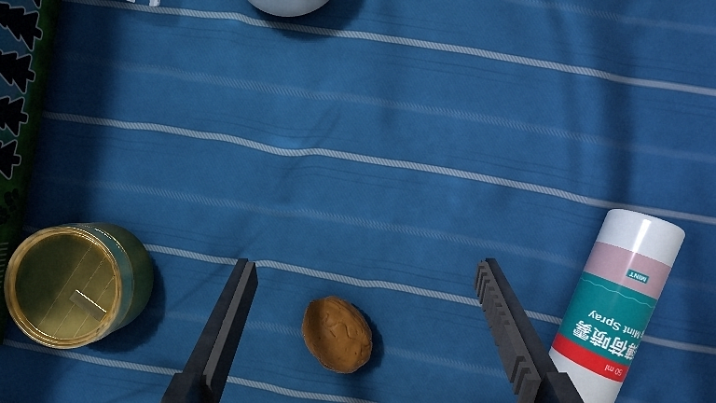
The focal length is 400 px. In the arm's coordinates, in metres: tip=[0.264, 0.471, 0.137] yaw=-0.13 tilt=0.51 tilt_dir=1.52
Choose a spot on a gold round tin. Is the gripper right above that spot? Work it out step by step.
Gold round tin: at (124, 239)
Spot straight below the gripper: (369, 250)
Error right in the image ≈ -0.135 m
Error up in the image ≈ 0.007 m
Image right, in the arm's axes = (cos(yaw), sin(yaw)) = (cos(-0.13), sin(-0.13)) = (0.992, -0.130)
Image up, in the arm's axes = (-sin(yaw), cos(yaw)) = (0.130, 0.992)
Move = error right · image right + error up · image up = -0.135 · (0.992, -0.130) + 0.007 · (0.130, 0.992) = (-0.133, 0.024) m
Goal = tip + move = (0.264, 0.471) + (-0.133, 0.024) = (0.131, 0.495) m
Length of the move = √((-0.133)² + 0.024²) = 0.135 m
Lined up (within 0.02 m)? 0.135 ≥ 0.02, so no
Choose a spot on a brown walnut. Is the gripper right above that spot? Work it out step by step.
Brown walnut: at (328, 315)
Spot straight below the gripper: (369, 250)
Error right in the image ≈ -0.019 m
Error up in the image ≈ -0.030 m
Image right, in the arm's axes = (cos(yaw), sin(yaw)) = (cos(-0.13), sin(-0.13)) = (0.992, -0.130)
Image up, in the arm's axes = (-sin(yaw), cos(yaw)) = (0.130, 0.992)
Move = error right · image right + error up · image up = -0.019 · (0.992, -0.130) + (-0.030) · (0.130, 0.992) = (-0.023, -0.027) m
Goal = tip + move = (0.264, 0.471) + (-0.023, -0.027) = (0.241, 0.444) m
Length of the move = √((-0.023)² + (-0.027)²) = 0.035 m
Lined up (within 0.02 m)? 0.035 ≥ 0.02, so no
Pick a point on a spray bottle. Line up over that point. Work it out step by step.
Spray bottle: at (624, 275)
Spot straight below the gripper: (369, 250)
Error right in the image ≈ 0.123 m
Error up in the image ≈ -0.007 m
Image right, in the arm's axes = (cos(yaw), sin(yaw)) = (cos(-0.13), sin(-0.13)) = (0.992, -0.130)
Image up, in the arm's axes = (-sin(yaw), cos(yaw)) = (0.130, 0.992)
Move = error right · image right + error up · image up = 0.123 · (0.992, -0.130) + (-0.007) · (0.130, 0.992) = (0.121, -0.023) m
Goal = tip + move = (0.264, 0.471) + (0.121, -0.023) = (0.385, 0.448) m
Length of the move = √(0.121² + (-0.023)²) = 0.123 m
Lined up before the move (within 0.02 m)? 0.123 ≥ 0.02, so no
